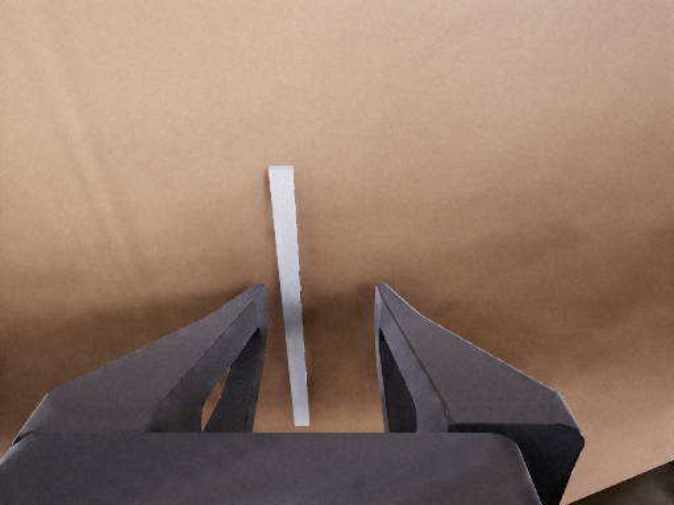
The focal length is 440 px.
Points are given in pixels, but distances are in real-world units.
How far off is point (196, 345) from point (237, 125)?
0.176ft

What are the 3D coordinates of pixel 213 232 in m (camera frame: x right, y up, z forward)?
(-0.036, 0.006, 0.126)

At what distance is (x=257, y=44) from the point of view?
95 mm

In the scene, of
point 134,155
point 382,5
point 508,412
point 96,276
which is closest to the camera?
point 508,412

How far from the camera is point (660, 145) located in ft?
0.36

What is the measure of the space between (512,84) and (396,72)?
1.07 inches

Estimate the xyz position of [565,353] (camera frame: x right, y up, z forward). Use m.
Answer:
(0.084, -0.037, 0.161)

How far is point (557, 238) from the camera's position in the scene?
12.9 centimetres

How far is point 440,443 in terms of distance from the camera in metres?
0.06

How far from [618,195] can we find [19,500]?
14.1 centimetres

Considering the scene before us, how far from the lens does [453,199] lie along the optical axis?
0.394ft

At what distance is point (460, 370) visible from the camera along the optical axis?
0.07m

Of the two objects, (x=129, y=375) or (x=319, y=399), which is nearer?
(x=129, y=375)

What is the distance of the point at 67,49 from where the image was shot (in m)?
0.10

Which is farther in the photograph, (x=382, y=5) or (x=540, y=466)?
(x=382, y=5)

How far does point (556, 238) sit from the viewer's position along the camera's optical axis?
129 mm

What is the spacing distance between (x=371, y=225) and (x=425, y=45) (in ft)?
0.16

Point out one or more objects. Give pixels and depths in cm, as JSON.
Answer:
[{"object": "white strip", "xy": [285, 191], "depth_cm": 11.6}]
